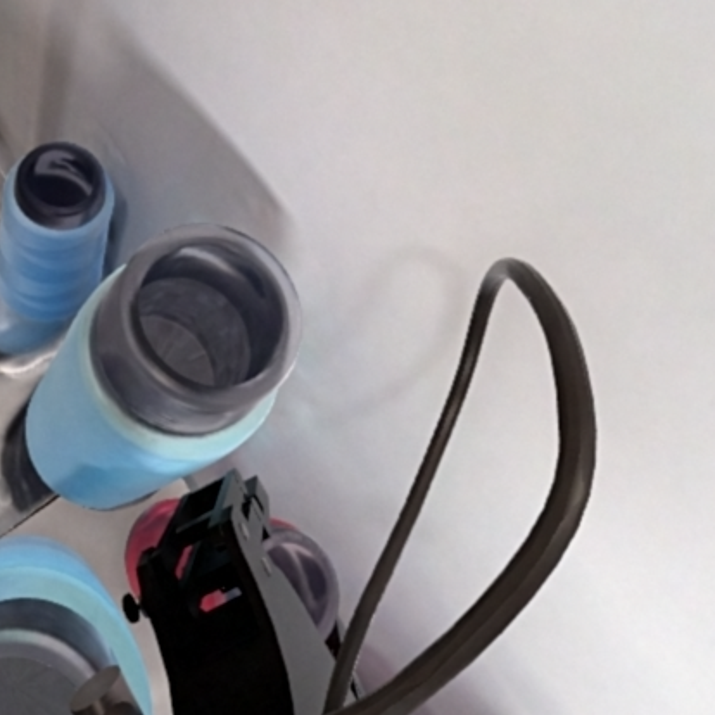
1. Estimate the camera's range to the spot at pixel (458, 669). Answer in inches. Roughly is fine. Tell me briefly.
Close to 3 in.
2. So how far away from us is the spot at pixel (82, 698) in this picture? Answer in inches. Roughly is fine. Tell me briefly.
Roughly 4 in.
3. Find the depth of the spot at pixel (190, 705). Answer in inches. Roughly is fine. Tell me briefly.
Roughly 5 in from the viewpoint.
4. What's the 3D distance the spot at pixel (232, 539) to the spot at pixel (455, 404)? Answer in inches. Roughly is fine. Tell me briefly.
Estimated: 2 in.
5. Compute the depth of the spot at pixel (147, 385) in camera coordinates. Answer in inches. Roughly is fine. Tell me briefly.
6 in.
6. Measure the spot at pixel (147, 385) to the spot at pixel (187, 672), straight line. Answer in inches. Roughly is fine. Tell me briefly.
2 in or so.
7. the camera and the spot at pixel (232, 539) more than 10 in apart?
No.
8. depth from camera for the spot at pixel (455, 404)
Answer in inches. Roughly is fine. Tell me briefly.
6 in, roughly.
